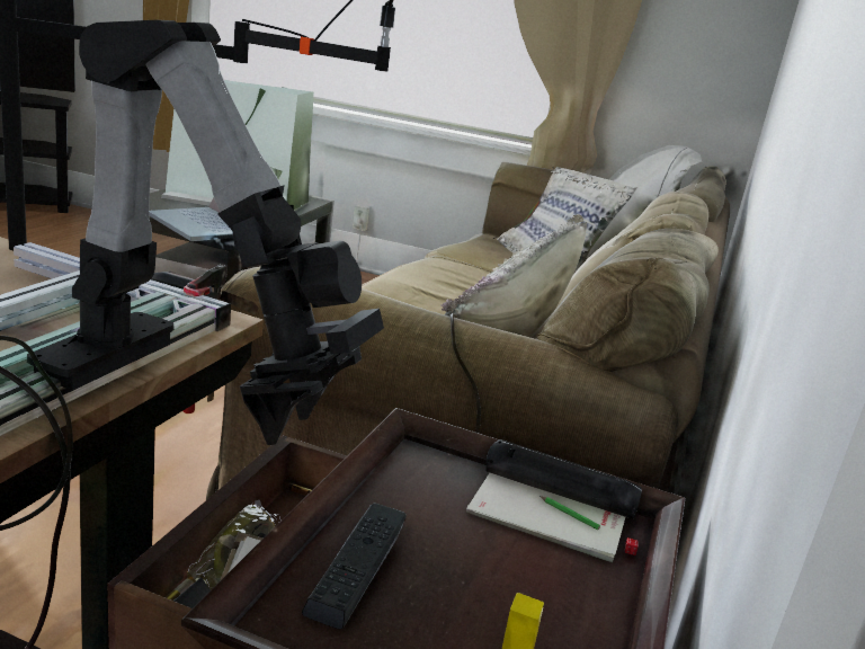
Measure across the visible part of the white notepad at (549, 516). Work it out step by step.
Actual span ≈ 18.9 cm
Opposite edges: (476, 492), (619, 540)
Apparent span = √((619 - 476)² + (540 - 492)²) = 151 px
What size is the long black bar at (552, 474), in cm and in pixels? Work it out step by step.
Actual span ≈ 20.9 cm
Opposite edges: (487, 453), (638, 502)
Apparent span = √((638 - 487)² + (502 - 453)²) = 159 px
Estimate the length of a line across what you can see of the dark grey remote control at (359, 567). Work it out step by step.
Actual span ≈ 4.6 cm
Opposite edges: (337, 554), (373, 575)
Apparent span = √((373 - 337)² + (575 - 554)²) = 42 px
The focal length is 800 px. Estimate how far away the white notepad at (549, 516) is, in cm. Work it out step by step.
Distance from the camera = focal length × actual span / apparent span = 800 × 18.9 / 151 = 100.1 cm
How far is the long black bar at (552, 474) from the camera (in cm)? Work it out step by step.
Distance from the camera = focal length × actual span / apparent span = 800 × 20.9 / 159 = 105.2 cm
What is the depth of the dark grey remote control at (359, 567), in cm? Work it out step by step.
Distance from the camera = focal length × actual span / apparent span = 800 × 4.6 / 42 = 87.6 cm
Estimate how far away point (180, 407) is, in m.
1.20
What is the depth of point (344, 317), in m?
1.46
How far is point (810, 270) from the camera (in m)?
0.76
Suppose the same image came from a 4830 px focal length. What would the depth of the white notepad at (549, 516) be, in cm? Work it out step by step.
Distance from the camera = focal length × actual span / apparent span = 4830 × 18.9 / 151 = 604.5 cm
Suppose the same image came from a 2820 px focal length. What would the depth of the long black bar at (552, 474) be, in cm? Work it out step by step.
Distance from the camera = focal length × actual span / apparent span = 2820 × 20.9 / 159 = 370.7 cm
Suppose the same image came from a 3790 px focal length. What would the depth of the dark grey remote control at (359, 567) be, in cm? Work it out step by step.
Distance from the camera = focal length × actual span / apparent span = 3790 × 4.6 / 42 = 415.1 cm
